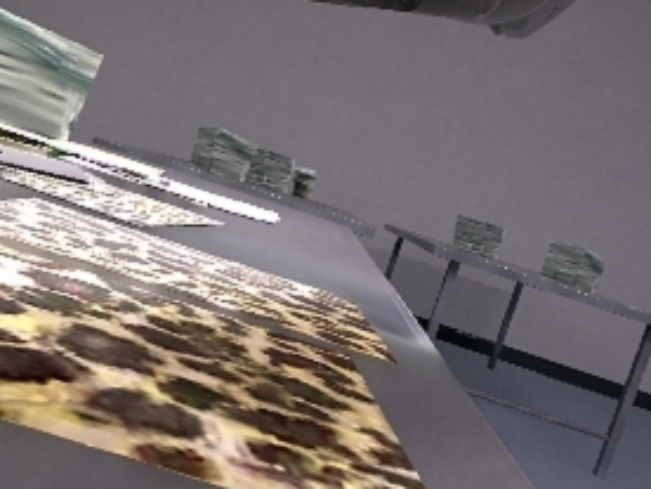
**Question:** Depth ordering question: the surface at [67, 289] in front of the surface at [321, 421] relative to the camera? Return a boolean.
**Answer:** false

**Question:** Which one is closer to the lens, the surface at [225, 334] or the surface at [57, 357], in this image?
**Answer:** surface at [57, 357]

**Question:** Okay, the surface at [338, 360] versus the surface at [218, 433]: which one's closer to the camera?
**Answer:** surface at [218, 433]

